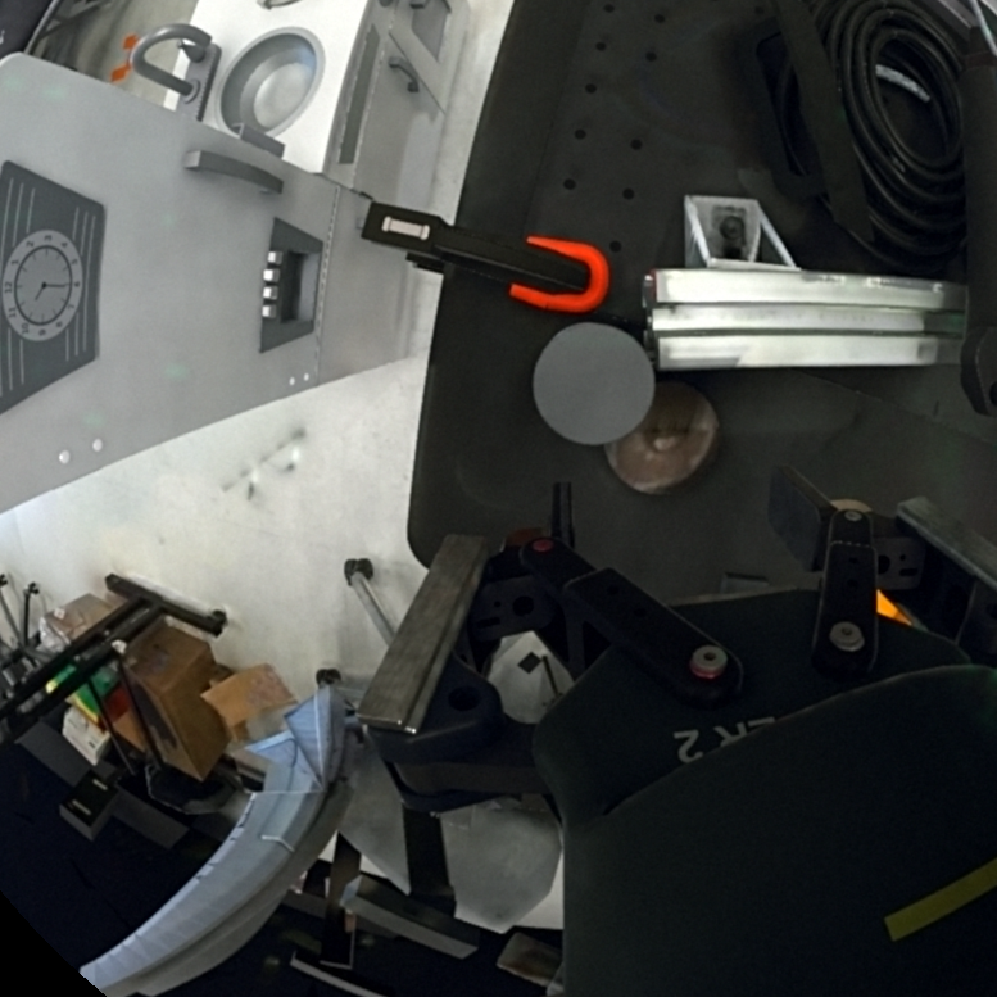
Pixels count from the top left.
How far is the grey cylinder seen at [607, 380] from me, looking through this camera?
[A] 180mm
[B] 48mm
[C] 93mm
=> A
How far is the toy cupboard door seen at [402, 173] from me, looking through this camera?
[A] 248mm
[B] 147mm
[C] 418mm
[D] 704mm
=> D
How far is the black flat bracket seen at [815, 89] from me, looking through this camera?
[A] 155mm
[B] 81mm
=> A
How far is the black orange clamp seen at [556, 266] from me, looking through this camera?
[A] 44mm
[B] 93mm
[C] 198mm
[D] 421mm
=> C
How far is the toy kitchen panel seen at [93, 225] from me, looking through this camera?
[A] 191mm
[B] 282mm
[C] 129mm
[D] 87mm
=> A
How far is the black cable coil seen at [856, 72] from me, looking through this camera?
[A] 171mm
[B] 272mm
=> A
